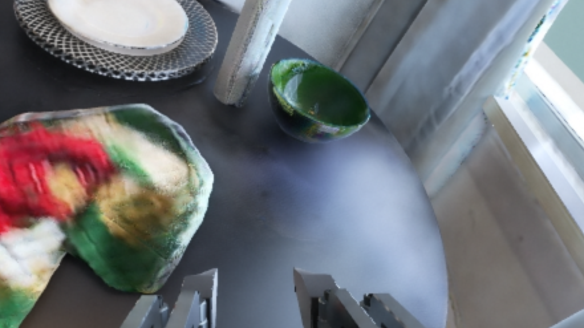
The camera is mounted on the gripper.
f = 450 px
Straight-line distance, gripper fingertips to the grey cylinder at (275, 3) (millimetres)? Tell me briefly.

Estimated at 336 mm.

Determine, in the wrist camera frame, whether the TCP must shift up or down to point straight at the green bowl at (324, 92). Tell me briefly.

In the picture, up.

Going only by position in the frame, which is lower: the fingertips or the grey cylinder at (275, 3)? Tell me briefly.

In the frame, the fingertips appear lower than the grey cylinder at (275, 3).

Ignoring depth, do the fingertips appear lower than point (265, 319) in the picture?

No.

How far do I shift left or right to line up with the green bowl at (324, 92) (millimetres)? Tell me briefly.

116 mm right, roughly.

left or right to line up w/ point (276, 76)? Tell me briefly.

Right, I think.

